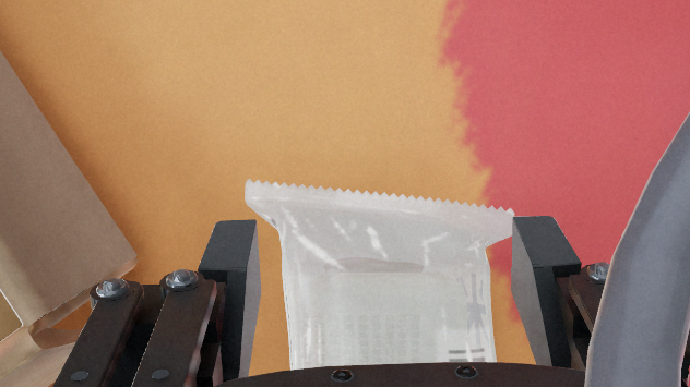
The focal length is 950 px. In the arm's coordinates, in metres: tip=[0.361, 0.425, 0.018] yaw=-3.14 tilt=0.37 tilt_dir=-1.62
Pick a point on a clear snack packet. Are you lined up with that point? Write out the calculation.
Clear snack packet: pixel (403, 299)
Where the gripper would land: (368, 233)
Gap right in the picture: about 0.008 m
Gap up in the picture: about -0.016 m
Picture right, in the arm's axes = (cos(yaw), sin(yaw)) = (cos(-3.14), sin(-3.14)) = (-1.000, -0.002)
Picture up, in the arm's axes = (-sin(yaw), cos(yaw)) = (0.002, -1.000)
Move = gap right * picture right + gap up * picture up = 0.008 * (-1.000, -0.002) + (-0.016) * (0.002, -1.000) = (-0.008, 0.016) m
Target = tip + move = (0.361, 0.425) + (-0.008, 0.016) = (0.353, 0.441) m
Length of the move = sqrt((-0.008)^2 + 0.016^2) = 0.018 m
Lined up (within 0.02 m)? 0.018 < 0.02, so yes
